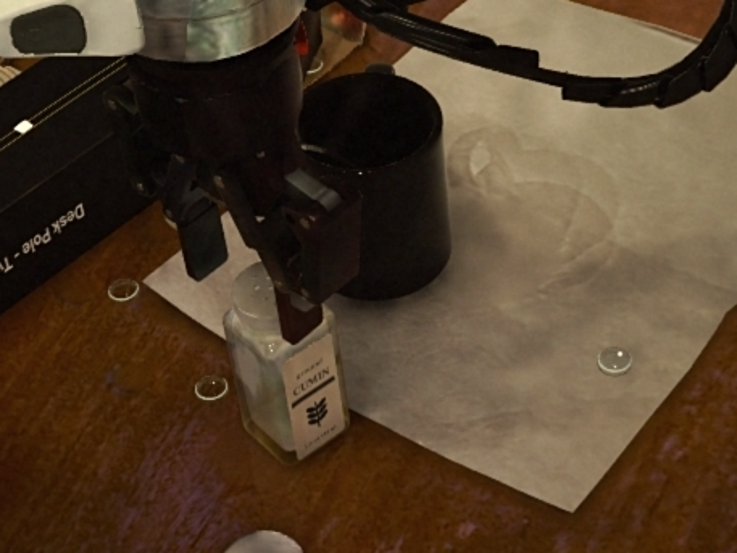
From the viewpoint of this shot, is point (629, 489) under 90 inches away?
Yes
Can you tell if point (134, 18) is closer to the camera than point (407, 133)?
Yes
How far is point (582, 376) from me, looking through this camera?
Around 39.0 inches
Work out how far point (542, 47) is from the camera's viewpoint.
Around 46.7 inches
What's the depth to point (95, 366)?
Around 40.5 inches
In this image, is point (349, 365) over 67 inches away from the camera?
No
